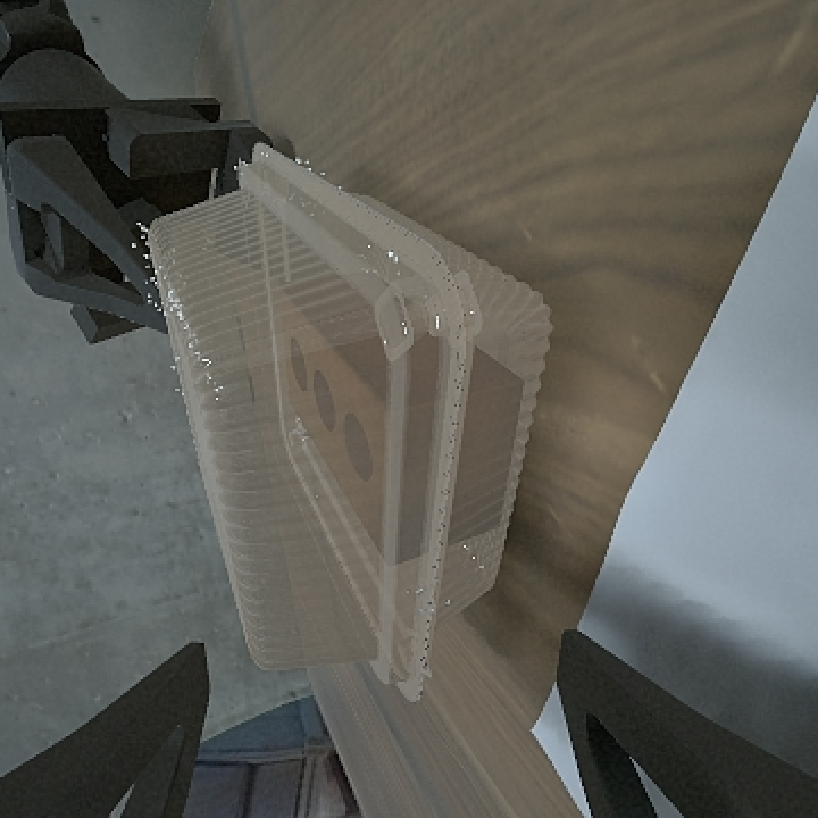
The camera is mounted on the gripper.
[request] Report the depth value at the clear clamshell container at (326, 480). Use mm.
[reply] ~113 mm.
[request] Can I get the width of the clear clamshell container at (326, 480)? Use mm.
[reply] ~97 mm.
